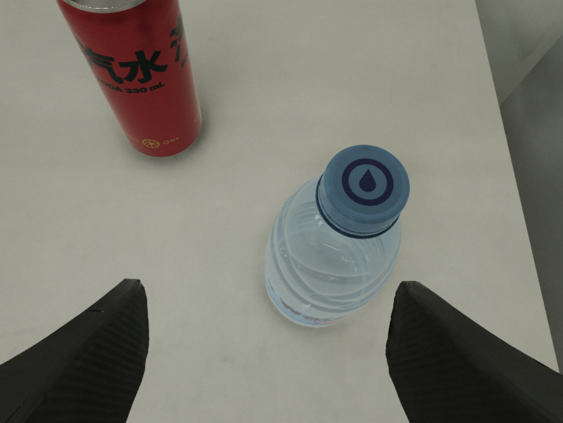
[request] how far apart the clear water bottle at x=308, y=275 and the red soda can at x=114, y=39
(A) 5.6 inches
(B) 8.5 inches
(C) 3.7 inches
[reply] A
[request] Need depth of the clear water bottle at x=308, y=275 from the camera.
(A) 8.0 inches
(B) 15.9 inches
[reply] A
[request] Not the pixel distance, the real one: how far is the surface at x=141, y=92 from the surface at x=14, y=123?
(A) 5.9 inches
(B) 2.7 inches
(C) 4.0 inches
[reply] A
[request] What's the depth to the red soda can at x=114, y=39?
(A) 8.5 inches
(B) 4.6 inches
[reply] A
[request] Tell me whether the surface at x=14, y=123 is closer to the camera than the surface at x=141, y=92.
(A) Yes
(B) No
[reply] B
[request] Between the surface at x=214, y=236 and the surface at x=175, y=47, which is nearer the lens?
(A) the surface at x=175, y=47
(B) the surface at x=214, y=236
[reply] A
